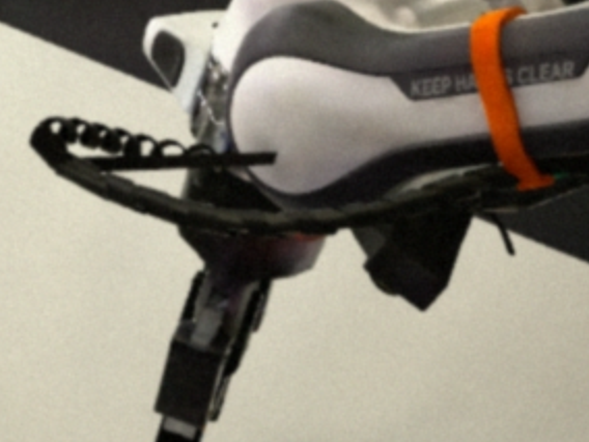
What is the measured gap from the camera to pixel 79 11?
2854 millimetres

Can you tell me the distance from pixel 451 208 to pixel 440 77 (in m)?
0.237

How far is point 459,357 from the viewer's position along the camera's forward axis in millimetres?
2373

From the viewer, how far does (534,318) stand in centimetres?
239.7

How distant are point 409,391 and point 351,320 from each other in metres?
0.059

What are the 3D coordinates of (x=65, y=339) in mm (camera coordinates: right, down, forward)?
(-132, 68, 2355)

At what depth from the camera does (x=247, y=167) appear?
181.3 centimetres

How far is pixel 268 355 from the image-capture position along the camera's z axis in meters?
2.361

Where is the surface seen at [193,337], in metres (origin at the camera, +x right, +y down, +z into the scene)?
(-0.048, 0.056, 1.964)

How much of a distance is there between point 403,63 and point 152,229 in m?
0.676

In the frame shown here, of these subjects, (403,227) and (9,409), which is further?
(9,409)

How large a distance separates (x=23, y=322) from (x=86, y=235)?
0.248ft

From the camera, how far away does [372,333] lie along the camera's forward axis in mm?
2379

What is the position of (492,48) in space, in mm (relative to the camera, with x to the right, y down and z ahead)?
(83, -72, 1726)

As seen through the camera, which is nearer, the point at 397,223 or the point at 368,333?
the point at 397,223

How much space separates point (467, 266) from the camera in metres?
2.417

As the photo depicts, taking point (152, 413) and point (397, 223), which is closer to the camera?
point (397, 223)

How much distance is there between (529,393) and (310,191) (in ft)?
1.940

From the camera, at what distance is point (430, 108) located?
1.751 m

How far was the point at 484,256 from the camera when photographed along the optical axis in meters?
2.424

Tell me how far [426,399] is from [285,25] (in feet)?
1.949
